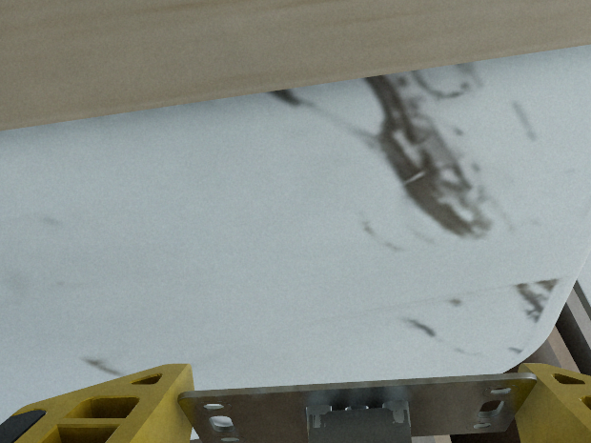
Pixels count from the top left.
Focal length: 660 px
Let me know the depth of the point at x=301, y=241. A rough figure will do.
=> 24 cm
Let me know the depth of the silver hinge plate at x=279, y=420. A rough figure will do.
=> 15 cm
Let me know the depth of the point at x=290, y=69. A rough figure will do.
=> 16 cm
Let me know the depth of the point at x=502, y=140. A rough figure will do.
=> 22 cm
